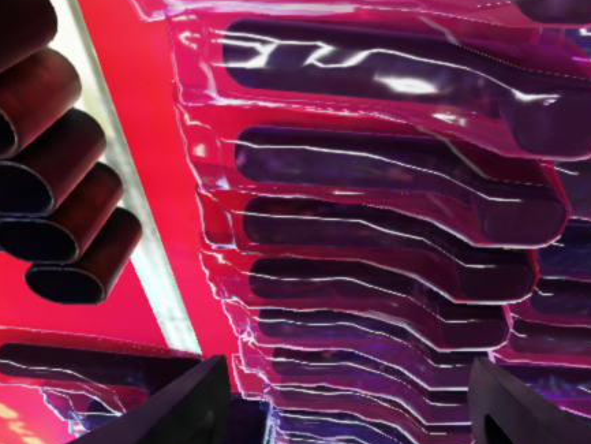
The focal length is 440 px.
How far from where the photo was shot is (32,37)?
6.99 inches

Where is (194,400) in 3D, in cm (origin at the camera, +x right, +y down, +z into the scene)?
(-2.0, 3.7, 9.1)

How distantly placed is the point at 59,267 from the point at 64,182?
0.040 meters

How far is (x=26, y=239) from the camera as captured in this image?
0.210 meters

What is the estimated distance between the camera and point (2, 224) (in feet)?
0.658

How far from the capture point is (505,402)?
0.082 m

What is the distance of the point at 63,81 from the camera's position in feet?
0.633

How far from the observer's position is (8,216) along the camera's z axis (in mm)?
191

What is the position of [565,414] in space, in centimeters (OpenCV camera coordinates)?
(5.0, 3.5, 6.9)

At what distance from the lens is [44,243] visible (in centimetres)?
21.1

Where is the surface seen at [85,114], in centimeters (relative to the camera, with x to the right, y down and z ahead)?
(-8.3, -4.1, 21.1)

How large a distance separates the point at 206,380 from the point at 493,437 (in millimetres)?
67

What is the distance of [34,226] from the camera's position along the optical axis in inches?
8.52

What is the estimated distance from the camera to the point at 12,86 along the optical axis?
17.2cm
